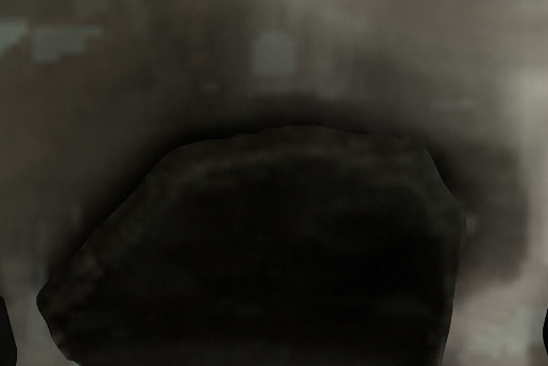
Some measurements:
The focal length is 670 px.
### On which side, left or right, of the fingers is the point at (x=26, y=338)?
left

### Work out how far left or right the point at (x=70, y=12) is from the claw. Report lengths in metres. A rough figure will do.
0.03 metres left

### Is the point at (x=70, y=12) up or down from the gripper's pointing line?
up

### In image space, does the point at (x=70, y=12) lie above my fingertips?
yes

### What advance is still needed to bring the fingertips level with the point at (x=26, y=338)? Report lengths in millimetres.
7 millimetres

